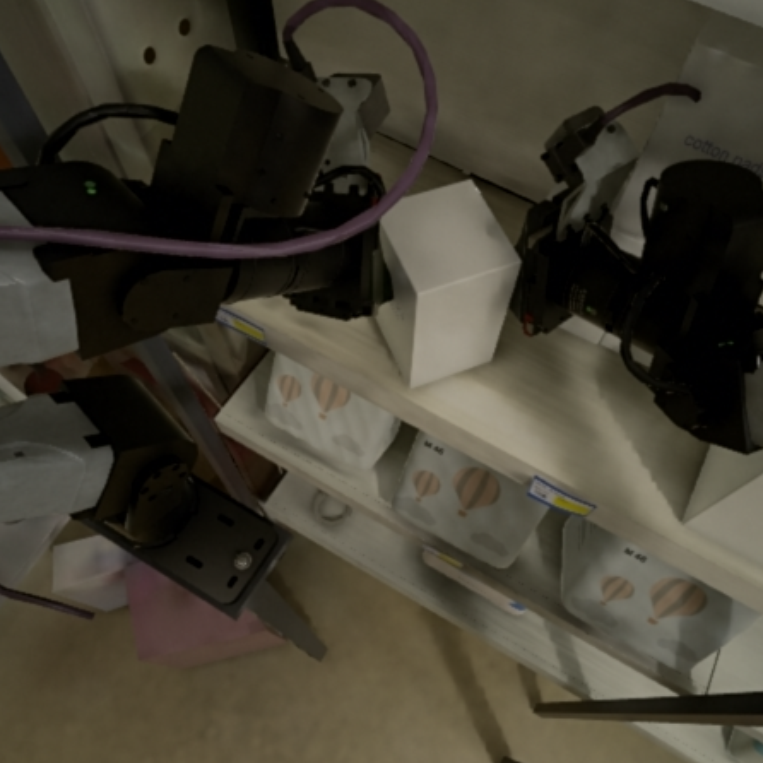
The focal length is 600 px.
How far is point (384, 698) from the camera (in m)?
1.708
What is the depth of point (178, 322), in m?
0.300
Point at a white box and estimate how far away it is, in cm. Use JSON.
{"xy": [476, 262], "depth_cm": 46.4}
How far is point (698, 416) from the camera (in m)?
0.350
